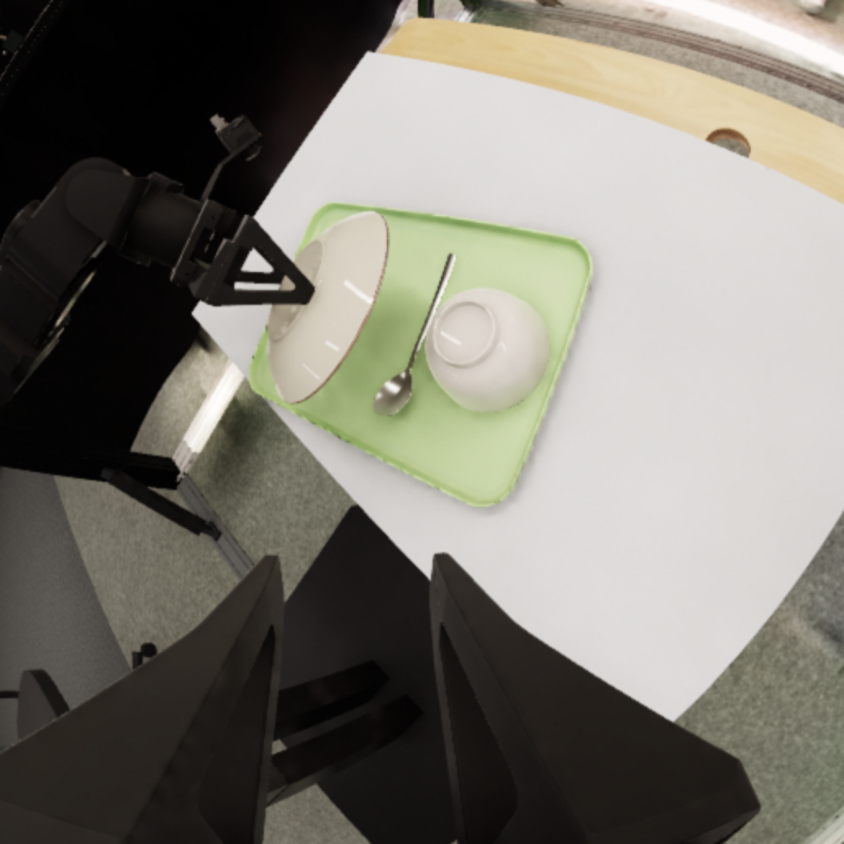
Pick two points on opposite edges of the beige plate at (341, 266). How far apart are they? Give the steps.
Physical span ~ 16.9 cm
Opposite edges: (280, 394), (368, 211)
Span in pixels = sqrt((368 - 280)**2 + (394 - 211)**2) = 203 px
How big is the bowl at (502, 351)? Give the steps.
Physical span ~ 11.0 cm
Opposite edges: (431, 322), (542, 378)
Span in pixels = sqrt((542 - 431)**2 + (378 - 322)**2) = 124 px
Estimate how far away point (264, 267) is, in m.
0.721
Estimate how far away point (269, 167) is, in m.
1.580
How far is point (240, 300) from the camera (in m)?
0.362
